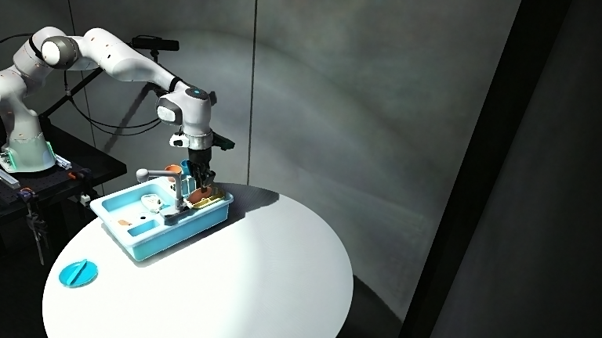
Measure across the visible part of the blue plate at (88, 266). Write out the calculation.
True size ≈ 8.1 cm
Edges: (78, 285), (94, 263)
Apparent size = √((94 - 78)² + (285 - 263)²) = 27 px
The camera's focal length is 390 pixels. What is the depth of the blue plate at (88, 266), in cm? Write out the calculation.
Distance from the camera = focal length × true size / apparent size = 390 × 8.1 / 27 = 117.0 cm
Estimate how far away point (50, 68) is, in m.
1.336
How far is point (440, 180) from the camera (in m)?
1.568
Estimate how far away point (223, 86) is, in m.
1.884
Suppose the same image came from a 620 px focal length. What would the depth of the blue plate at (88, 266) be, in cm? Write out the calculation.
Distance from the camera = focal length × true size / apparent size = 620 × 8.1 / 27 = 186.0 cm
